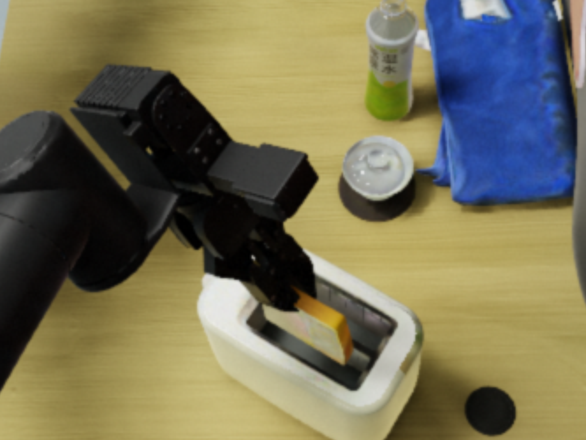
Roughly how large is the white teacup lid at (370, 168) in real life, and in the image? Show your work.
Actual span ~ 7.4 cm
Opposite edges: (347, 168), (406, 168)
Apparent span = 406 - 347 = 59 px
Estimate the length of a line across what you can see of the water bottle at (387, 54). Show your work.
Actual span ~ 5.5 cm
Opposite edges: (367, 54), (413, 56)
Apparent span = sqrt((413 - 367)**2 + (56 - 54)**2) = 46 px
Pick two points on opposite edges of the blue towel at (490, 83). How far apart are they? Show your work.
Actual span ~ 17.1 cm
Opposite edges: (436, 84), (569, 82)
Apparent span = sqrt((569 - 436)**2 + (84 - 82)**2) = 133 px
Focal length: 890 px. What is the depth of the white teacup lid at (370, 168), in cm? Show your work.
Distance = focal length * actual span / apparent span = 890 * 7.4 / 59 = 111.6 cm
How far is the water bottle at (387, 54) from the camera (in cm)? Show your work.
Distance = focal length * actual span / apparent span = 890 * 5.5 / 46 = 106.4 cm
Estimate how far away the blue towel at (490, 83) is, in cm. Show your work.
Distance = focal length * actual span / apparent span = 890 * 17.1 / 133 = 114.4 cm
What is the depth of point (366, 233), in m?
1.14
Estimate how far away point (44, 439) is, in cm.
105.9
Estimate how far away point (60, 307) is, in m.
1.13
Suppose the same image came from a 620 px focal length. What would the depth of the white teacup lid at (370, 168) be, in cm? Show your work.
Distance = focal length * actual span / apparent span = 620 * 7.4 / 59 = 77.8 cm
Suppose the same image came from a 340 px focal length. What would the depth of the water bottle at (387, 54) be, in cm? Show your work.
Distance = focal length * actual span / apparent span = 340 * 5.5 / 46 = 40.7 cm
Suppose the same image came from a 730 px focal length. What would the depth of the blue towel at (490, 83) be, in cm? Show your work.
Distance = focal length * actual span / apparent span = 730 * 17.1 / 133 = 93.9 cm
